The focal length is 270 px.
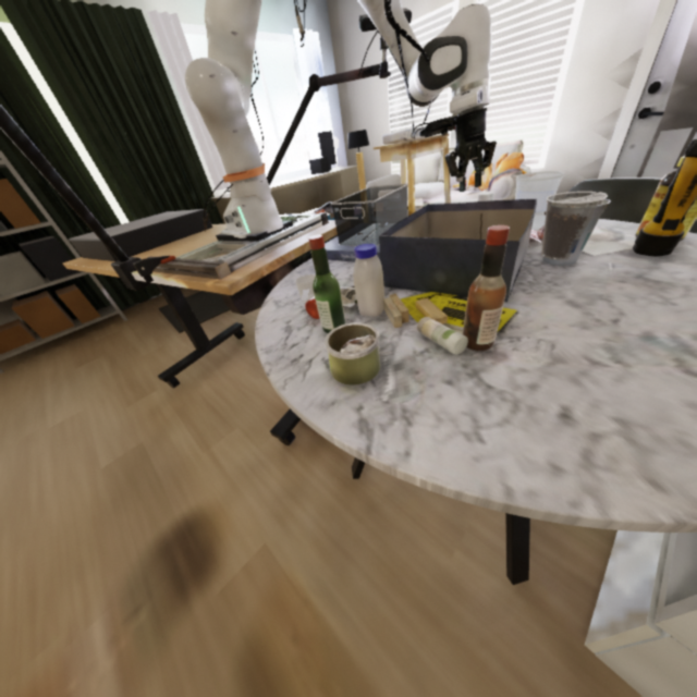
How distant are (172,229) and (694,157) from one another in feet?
5.351

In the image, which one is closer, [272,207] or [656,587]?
[656,587]

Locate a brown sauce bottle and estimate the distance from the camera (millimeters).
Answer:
(488, 318), 382 millimeters

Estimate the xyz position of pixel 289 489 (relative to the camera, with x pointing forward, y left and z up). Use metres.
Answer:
(1.055, 0.233, -0.554)

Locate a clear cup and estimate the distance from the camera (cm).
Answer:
(573, 207), 52.4 cm

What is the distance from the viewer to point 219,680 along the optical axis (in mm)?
689

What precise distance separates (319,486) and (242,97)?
4.084ft

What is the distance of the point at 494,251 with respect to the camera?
0.337 metres

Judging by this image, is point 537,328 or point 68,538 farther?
point 68,538

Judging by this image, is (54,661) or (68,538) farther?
(68,538)

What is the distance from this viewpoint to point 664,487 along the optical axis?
0.244 m

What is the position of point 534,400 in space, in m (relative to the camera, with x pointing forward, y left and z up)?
(0.337, -0.233, -0.065)

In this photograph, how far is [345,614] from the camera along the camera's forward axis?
750 mm

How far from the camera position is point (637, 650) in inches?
18.40

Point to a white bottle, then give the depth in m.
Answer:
[370, 289], 0.503 m

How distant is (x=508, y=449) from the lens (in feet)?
0.961

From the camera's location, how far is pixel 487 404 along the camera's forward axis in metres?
0.342

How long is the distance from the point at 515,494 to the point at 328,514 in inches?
34.26

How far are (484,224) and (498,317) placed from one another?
18.64 inches

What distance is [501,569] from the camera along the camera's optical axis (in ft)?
2.552
